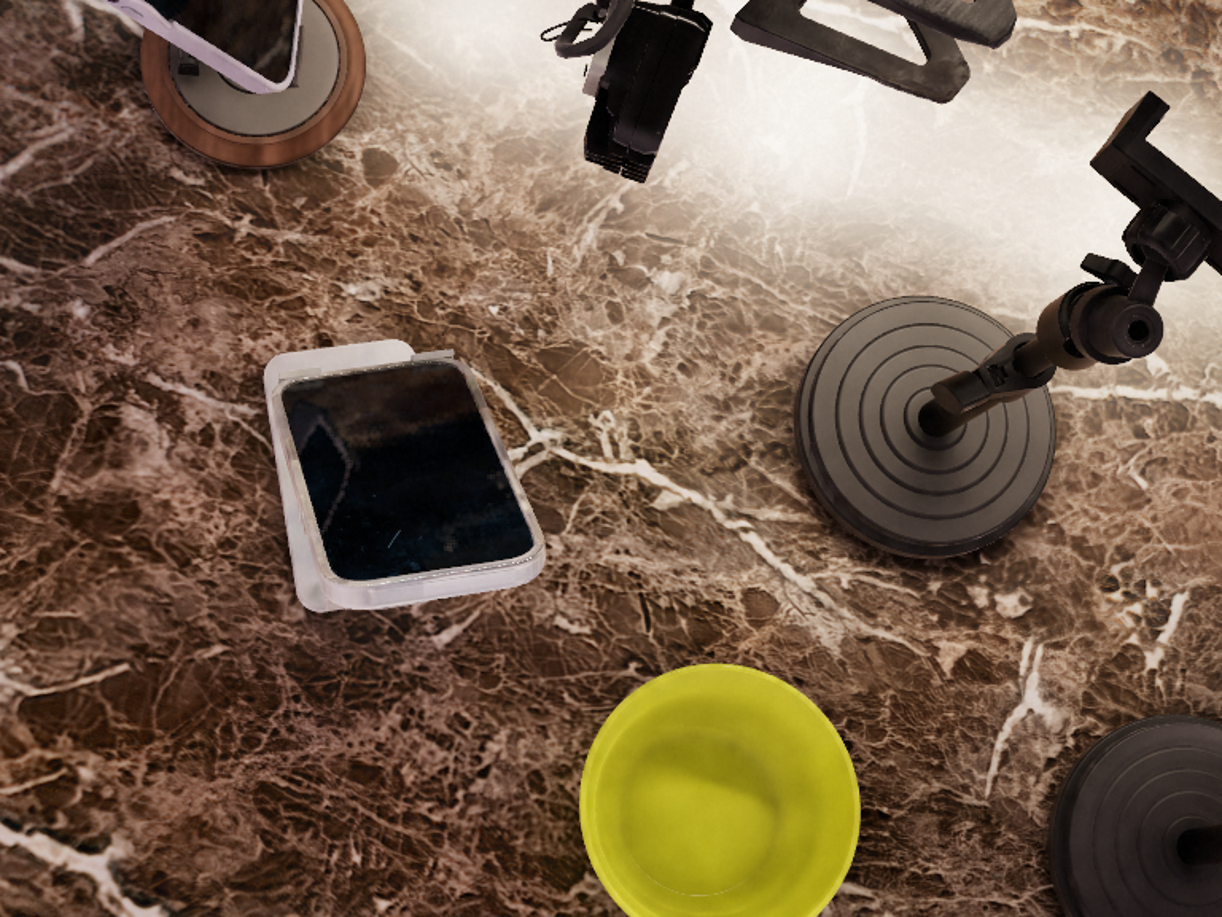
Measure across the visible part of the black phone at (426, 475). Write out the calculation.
Real size ~ 7.9 cm
Edges: (297, 509), (507, 455)
Apparent size = sqrt((507 - 297)**2 + (509 - 455)**2) = 217 px
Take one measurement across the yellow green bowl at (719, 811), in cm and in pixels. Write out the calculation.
Real size ~ 11.3 cm
Edges: (579, 790), (858, 790)
Apparent size = 858 - 579 = 279 px
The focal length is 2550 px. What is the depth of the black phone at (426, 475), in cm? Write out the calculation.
Distance = focal length * real size / apparent size = 2550 * 7.9 / 217 = 92.8 cm
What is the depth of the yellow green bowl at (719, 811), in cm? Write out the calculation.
Distance = focal length * real size / apparent size = 2550 * 11.3 / 279 = 103.3 cm
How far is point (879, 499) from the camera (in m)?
1.08
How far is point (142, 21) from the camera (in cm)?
93.9
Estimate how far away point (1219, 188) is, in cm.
115.8
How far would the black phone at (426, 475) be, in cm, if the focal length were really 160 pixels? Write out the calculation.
Distance = focal length * real size / apparent size = 160 * 7.9 / 217 = 5.8 cm
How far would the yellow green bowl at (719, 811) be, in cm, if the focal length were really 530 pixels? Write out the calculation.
Distance = focal length * real size / apparent size = 530 * 11.3 / 279 = 21.5 cm
